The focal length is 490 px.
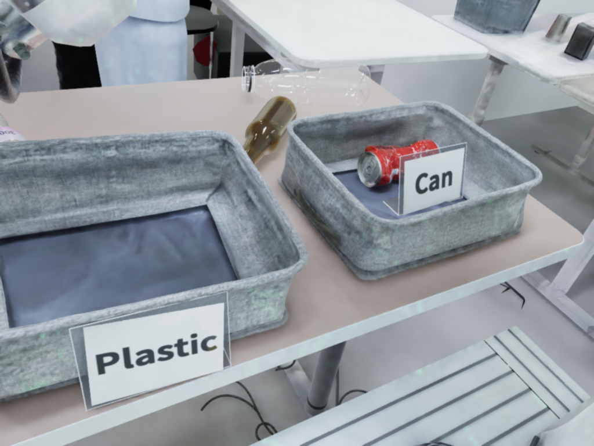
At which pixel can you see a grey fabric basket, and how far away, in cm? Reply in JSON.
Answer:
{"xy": [386, 244], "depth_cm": 53.3}

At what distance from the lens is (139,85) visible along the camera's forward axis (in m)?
0.85

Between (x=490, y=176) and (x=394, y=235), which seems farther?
(x=490, y=176)

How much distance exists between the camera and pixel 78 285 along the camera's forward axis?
47.8cm

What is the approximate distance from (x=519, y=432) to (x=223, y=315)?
41.4cm

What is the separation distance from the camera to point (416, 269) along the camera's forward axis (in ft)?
1.90

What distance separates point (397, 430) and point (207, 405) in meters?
0.88

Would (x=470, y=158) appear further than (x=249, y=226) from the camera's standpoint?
Yes

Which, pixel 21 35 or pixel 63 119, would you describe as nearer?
pixel 21 35

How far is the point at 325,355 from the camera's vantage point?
115.1cm

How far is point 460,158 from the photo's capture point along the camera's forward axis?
67.3cm

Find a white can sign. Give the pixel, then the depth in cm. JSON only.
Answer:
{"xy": [446, 175], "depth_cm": 66.9}

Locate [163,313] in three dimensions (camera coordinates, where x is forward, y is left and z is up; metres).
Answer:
(0.387, 0.105, -0.072)

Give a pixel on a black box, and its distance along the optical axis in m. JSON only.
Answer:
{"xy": [578, 40], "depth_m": 1.702}

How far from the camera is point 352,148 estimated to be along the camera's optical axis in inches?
28.82

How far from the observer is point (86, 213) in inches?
21.55

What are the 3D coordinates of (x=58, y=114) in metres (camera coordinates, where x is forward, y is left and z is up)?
(0.739, 0.360, 0.163)

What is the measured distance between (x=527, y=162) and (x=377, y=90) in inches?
16.30

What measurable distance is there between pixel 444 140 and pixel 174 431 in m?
1.00

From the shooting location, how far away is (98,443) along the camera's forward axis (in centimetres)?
121.5

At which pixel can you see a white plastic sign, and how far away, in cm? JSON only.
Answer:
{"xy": [139, 341], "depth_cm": 38.7}

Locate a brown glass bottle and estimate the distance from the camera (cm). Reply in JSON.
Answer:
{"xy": [271, 130], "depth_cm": 69.7}

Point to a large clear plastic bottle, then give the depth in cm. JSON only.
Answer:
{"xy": [314, 75], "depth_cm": 83.2}
